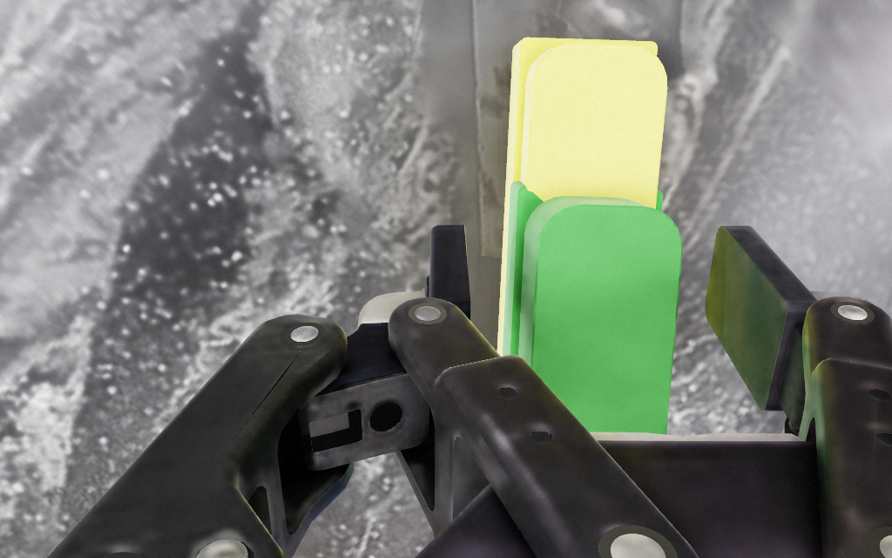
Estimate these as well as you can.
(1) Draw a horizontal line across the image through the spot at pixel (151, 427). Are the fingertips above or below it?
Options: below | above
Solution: above
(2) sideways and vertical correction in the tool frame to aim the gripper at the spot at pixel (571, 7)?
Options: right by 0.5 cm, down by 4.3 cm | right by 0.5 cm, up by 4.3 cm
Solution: right by 0.5 cm, up by 4.3 cm
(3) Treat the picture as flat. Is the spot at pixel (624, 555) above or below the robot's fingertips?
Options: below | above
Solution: below
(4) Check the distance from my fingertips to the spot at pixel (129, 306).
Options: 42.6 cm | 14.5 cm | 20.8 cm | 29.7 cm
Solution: 14.5 cm
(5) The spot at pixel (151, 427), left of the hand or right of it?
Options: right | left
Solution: left
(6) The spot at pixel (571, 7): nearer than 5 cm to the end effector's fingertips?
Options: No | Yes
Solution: No
